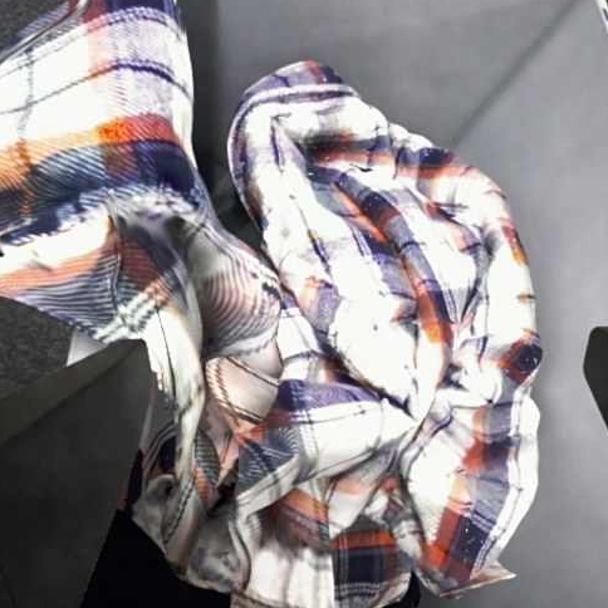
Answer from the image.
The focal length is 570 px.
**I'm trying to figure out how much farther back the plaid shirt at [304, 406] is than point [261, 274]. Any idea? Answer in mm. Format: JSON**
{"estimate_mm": 51}

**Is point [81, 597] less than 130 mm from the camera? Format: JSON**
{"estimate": true}

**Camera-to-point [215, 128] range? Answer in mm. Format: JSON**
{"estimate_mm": 699}

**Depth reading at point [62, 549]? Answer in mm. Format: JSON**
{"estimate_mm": 78}

